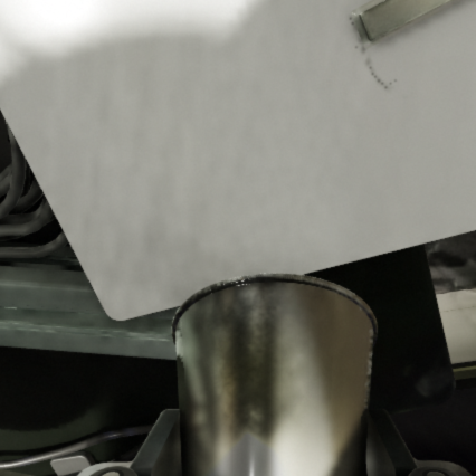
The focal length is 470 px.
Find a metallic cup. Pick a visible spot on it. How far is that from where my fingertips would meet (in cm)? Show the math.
Where the fingertips would meet: pixel (273, 436), depth ~ 15.1 cm
Metallic cup: pixel (288, 345), depth ~ 13.1 cm
Ahead = object depth - fingertip depth = 13.1 - 15.1 = -2.0 cm
Right of the fingertips ~ 0.4 cm
Down from the fingertips ~ -3.4 cm
Distance = sqrt(ahead**2 + right**2 + down**2) = sqrt((-2.0)**2 + 0.4**2 + (-3.4)**2) = 4.0 cm
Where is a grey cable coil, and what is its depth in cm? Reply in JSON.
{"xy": [2, 224], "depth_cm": 22.5}
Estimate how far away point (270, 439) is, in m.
0.12
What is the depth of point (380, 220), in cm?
18.8
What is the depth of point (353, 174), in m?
0.18
